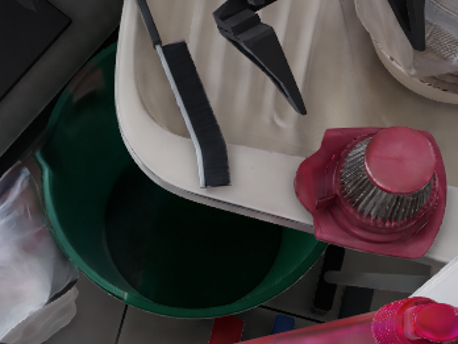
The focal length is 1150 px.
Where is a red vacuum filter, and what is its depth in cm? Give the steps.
Location: (363, 179)
Endpoints: (295, 177), (446, 198)
Apparent size = √((446 - 295)² + (198 - 177)²) = 152 px
Physical size ≈ 11.4 cm
Depth = focal length · physical size / apparent size = 1150 · 11.4 / 152 = 86.2 cm
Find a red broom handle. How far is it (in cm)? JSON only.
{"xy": [352, 334], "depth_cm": 66.3}
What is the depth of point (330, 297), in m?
1.683
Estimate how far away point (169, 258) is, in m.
1.789
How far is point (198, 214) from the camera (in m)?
1.804
